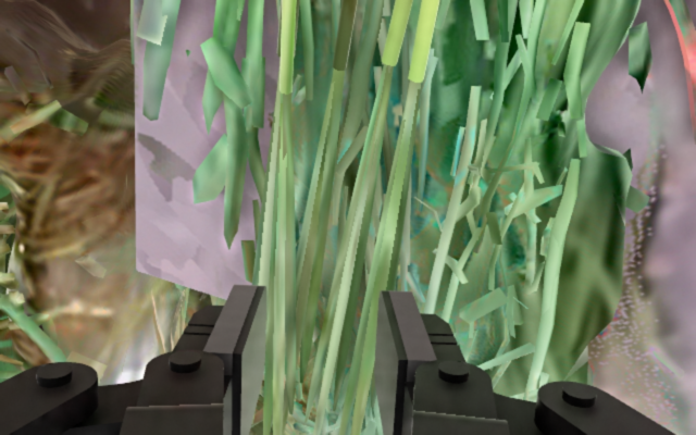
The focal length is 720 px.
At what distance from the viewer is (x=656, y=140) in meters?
0.29

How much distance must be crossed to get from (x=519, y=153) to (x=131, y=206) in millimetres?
312

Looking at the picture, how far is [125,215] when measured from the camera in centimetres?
49.6

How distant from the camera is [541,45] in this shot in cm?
25.6

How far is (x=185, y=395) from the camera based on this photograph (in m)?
0.10

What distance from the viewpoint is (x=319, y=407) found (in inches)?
14.85

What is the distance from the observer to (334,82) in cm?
26.2

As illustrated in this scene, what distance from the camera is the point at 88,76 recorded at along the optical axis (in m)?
0.50

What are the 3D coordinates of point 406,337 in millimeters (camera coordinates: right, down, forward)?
(11, 22, 130)

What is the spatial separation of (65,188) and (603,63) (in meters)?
0.34

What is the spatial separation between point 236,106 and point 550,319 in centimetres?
16.5

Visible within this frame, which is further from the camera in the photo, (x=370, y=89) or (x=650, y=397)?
(x=650, y=397)

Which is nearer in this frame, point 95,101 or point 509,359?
point 509,359

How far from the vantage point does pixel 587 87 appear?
0.881ft

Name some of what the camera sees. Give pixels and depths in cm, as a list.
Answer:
- green onion stalk [284, 176]: 28.2 cm

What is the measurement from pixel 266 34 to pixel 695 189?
0.19 metres

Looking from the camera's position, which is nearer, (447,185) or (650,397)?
(447,185)

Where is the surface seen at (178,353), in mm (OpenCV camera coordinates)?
(-27, 22, 113)
